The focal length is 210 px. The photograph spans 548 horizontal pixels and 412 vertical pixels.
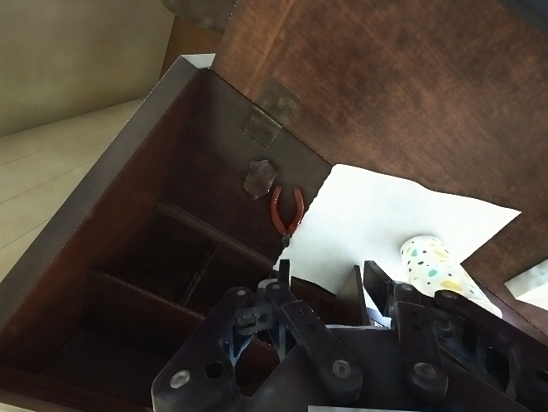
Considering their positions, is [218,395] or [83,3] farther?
[83,3]

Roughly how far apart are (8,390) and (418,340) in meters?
0.309

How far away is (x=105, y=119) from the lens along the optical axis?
81.4 cm

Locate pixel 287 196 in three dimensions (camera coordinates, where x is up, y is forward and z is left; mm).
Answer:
(13, 316, -23)

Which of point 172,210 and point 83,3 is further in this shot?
point 83,3

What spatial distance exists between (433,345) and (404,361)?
0.014 m

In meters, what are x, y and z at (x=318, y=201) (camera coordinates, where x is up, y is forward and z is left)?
(0.007, 0.308, -0.067)

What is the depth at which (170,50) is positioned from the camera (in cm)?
95.9

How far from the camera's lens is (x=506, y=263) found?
309 mm

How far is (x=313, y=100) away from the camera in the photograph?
23.6cm

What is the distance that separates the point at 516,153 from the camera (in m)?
0.225

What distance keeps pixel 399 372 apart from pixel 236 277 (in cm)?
42.2

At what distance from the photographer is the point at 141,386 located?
409mm

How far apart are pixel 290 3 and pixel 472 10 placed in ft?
0.517

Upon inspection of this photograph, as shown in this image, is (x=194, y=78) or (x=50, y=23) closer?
(x=194, y=78)

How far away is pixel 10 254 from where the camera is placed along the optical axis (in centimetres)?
45.8

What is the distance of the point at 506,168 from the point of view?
23.6 cm
